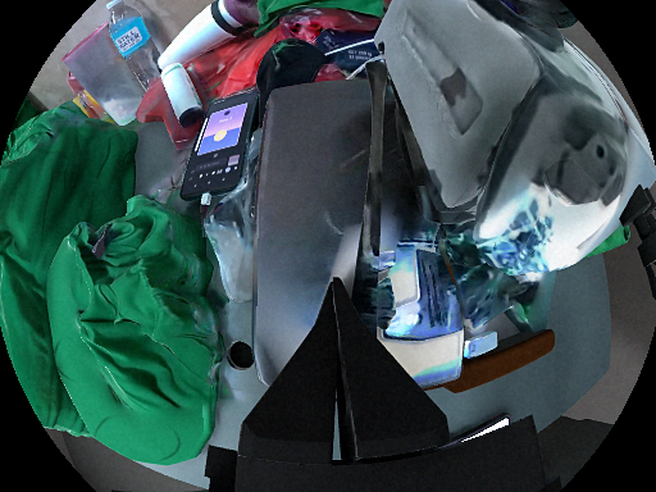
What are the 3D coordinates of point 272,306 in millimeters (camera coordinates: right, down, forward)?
(-29, 31, 114)

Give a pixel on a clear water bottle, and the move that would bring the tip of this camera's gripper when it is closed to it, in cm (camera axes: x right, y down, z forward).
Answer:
[142, 64], offset (-31.4, -32.4, 10.6)

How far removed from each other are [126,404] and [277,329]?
197 millimetres

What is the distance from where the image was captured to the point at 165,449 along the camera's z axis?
13.2cm

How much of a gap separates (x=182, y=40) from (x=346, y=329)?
1.400 ft

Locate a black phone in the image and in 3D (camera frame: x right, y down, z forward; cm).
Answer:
(215,159), at (-12.1, -9.3, 21.9)

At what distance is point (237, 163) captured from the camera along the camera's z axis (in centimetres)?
21.2

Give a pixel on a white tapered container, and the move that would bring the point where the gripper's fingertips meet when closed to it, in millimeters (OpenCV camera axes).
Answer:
[205,26], offset (-174, -327, 80)

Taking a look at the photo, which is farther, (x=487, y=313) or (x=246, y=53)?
(x=246, y=53)

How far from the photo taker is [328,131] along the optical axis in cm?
14.8

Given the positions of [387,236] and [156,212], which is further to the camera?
[156,212]

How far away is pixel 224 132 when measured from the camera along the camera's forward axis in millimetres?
229

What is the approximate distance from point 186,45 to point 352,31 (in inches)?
9.77

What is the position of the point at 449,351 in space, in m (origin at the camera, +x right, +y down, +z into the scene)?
(0.067, 0.058, 0.107)

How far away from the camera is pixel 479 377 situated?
118 mm

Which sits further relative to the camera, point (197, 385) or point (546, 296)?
point (197, 385)

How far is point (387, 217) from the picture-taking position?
128 mm

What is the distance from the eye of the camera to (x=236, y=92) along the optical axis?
0.248 m

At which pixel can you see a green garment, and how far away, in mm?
[156,328], 134 mm

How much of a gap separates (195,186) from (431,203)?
0.222m

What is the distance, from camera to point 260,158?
0.142 meters
